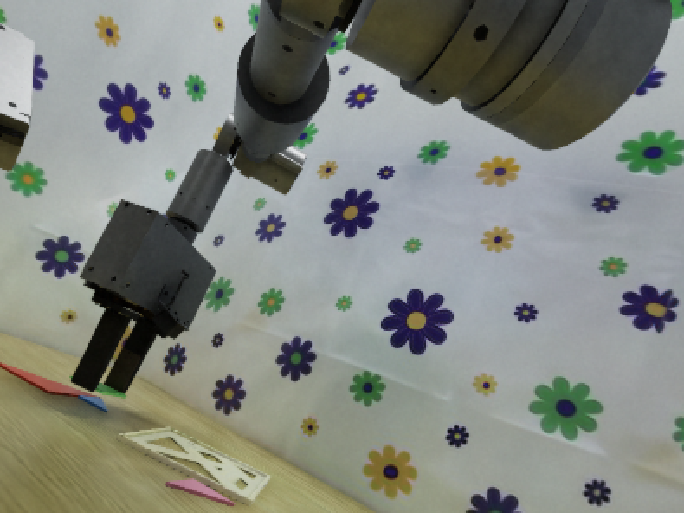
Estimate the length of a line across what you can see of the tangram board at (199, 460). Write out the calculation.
True size ≈ 13.1 cm
Edges: (140, 431), (261, 492)
Size in pixels = √((261 - 140)² + (492 - 431)²) = 136 px
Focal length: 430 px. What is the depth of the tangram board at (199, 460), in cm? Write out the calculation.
Depth = focal length · true size / size in pixels = 430 · 13.1 / 136 = 41.4 cm
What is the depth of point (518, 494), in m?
0.509
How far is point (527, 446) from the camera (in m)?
0.523
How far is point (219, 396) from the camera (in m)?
0.766
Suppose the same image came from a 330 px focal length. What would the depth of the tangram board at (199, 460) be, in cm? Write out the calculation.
Depth = focal length · true size / size in pixels = 330 · 13.1 / 136 = 31.8 cm
